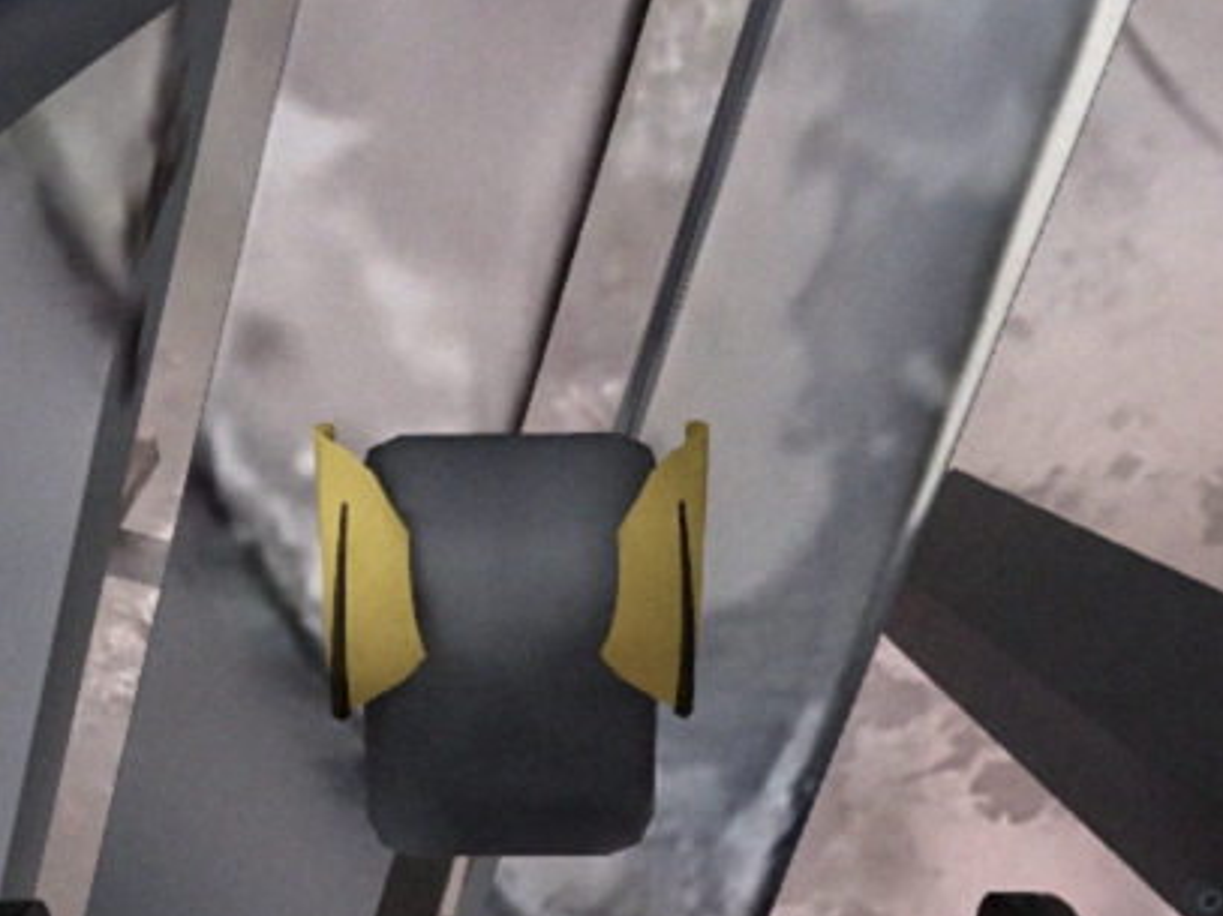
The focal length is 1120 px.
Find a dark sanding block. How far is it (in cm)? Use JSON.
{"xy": [467, 542], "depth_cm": 17.8}
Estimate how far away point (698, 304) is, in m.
0.184
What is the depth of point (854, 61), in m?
0.175
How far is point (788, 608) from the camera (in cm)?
19.7
